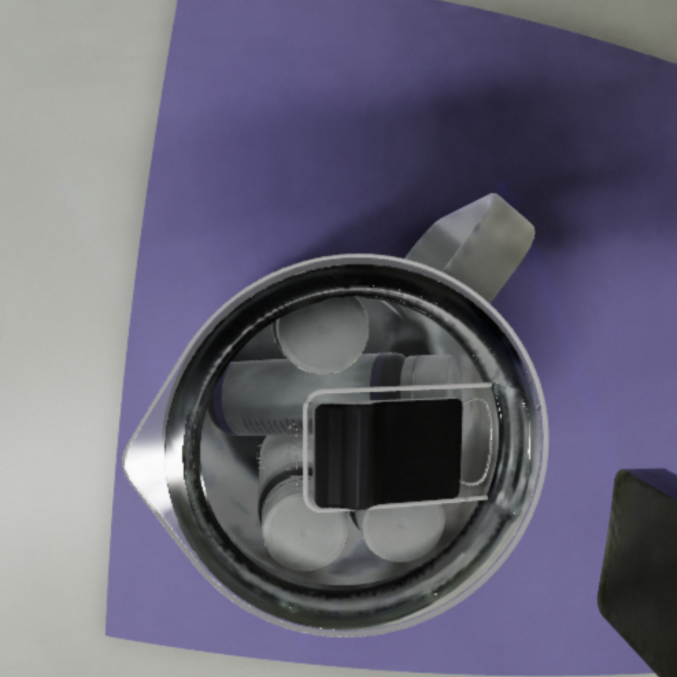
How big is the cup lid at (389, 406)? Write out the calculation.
Physical size ≈ 8.5 cm
Opposite edges: (212, 585), (491, 305)
Size in pixels = √((491 − 212)² + (585 − 305)²) = 395 px
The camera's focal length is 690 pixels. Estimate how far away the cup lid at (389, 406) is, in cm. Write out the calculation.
Depth = focal length × physical size ÷ size in pixels = 690 × 8.5 ÷ 395 = 14.8 cm
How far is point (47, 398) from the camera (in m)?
0.250
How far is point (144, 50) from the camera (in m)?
0.233
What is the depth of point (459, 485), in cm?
15.4
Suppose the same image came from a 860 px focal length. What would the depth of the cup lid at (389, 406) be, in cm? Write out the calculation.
Depth = focal length × physical size ÷ size in pixels = 860 × 8.5 ÷ 395 = 18.5 cm
